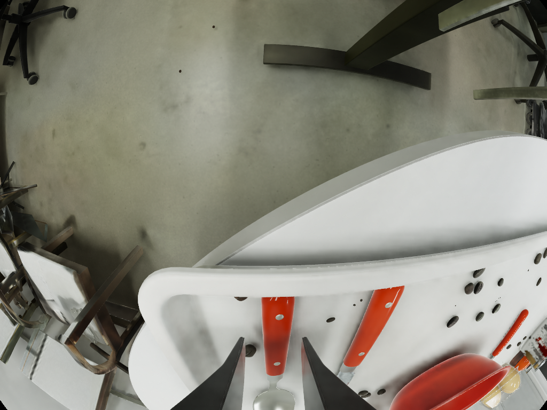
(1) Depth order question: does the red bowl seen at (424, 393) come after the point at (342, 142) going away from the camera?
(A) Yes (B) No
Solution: (B)
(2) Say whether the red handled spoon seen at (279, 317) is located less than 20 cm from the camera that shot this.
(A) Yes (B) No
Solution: (A)
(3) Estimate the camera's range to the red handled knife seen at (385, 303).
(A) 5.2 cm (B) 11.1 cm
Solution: (B)
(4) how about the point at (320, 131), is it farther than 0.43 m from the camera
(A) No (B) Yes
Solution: (B)
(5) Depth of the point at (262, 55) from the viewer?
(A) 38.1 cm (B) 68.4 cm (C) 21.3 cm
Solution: (B)
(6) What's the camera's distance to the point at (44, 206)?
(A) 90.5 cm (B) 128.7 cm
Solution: (A)
